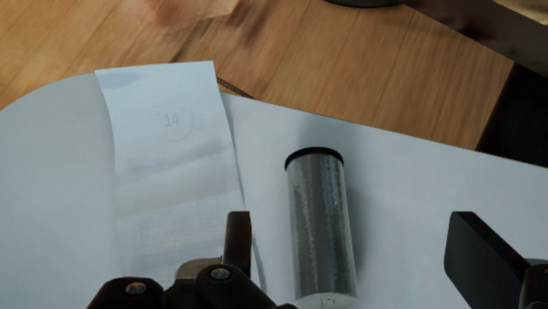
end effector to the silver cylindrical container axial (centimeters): 8
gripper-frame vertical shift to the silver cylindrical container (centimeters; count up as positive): -4
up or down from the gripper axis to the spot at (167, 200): down
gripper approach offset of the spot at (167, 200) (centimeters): 14
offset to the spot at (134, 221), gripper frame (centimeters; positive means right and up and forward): (-10, -6, 13)
